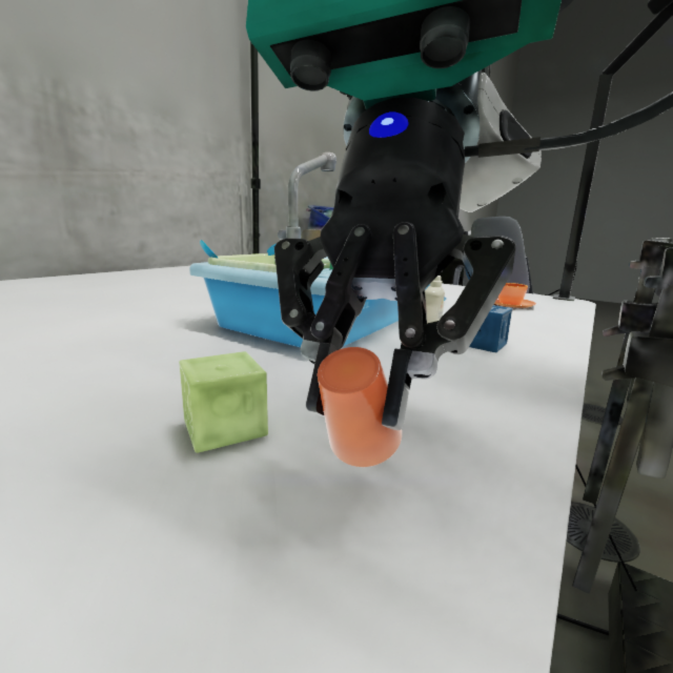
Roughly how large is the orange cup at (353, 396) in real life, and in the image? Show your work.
Real span: about 6.3 cm
Edge pixels: (340, 349), (373, 465)
Apparent span = sqrt((373 - 340)^2 + (465 - 349)^2) = 121 px
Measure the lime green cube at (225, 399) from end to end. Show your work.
Real span: about 7.4 cm
Edge pixels: (219, 354), (231, 444)
Apparent span = sqrt((231 - 219)^2 + (444 - 354)^2) = 91 px
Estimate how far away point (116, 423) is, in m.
0.31
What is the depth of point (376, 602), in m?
0.17
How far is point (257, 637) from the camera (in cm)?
15.4
